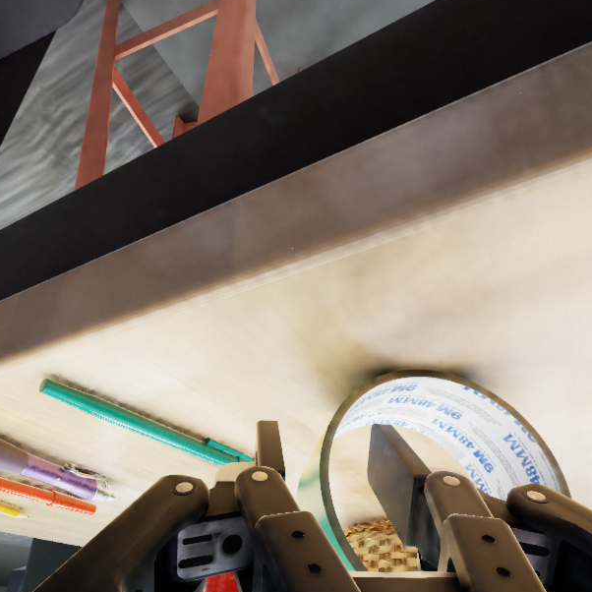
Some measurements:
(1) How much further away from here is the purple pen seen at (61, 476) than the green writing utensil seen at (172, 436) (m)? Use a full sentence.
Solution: With the green writing utensil seen at (172, 436) set to zero depth, the purple pen seen at (61, 476) sits at 0.041 m.
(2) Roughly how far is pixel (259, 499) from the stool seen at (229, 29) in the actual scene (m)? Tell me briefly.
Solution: Pixel (259, 499) and the stool seen at (229, 29) are 0.780 m apart.
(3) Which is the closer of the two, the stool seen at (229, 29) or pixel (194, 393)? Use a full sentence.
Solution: Of the two, the stool seen at (229, 29) and pixel (194, 393), the one nearest the camera is pixel (194, 393).
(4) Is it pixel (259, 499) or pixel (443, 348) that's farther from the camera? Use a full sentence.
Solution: Checking pixel (259, 499) against pixel (443, 348), the farther from the camera turns out to be pixel (443, 348).
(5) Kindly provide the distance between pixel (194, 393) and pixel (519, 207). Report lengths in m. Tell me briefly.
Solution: The straight-line distance between pixel (194, 393) and pixel (519, 207) is 0.135 m.
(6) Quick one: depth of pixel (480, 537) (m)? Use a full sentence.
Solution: As far as I can tell, pixel (480, 537) is 0.093 m from the camera.
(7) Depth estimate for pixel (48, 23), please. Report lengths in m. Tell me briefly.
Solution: Pixel (48, 23) is at a depth of 0.485 m.
